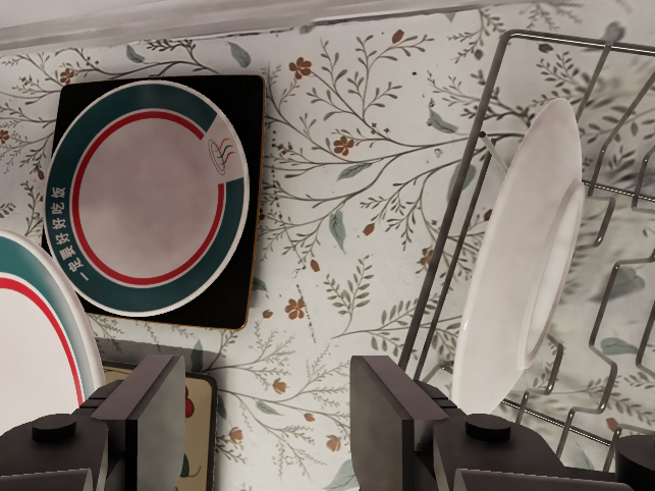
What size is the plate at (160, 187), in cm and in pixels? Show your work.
Real size ~ 19.6 cm
Edge pixels: (146, 80), (146, 315)
Apparent size = 315 - 80 = 235 px
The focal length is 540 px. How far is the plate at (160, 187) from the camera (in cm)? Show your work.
Depth = focal length * real size / apparent size = 540 * 19.6 / 235 = 45.0 cm
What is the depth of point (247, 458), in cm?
41.5
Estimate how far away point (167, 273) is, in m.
0.44
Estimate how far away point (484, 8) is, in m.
0.40
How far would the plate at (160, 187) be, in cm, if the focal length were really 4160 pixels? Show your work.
Depth = focal length * real size / apparent size = 4160 * 19.6 / 235 = 347.0 cm
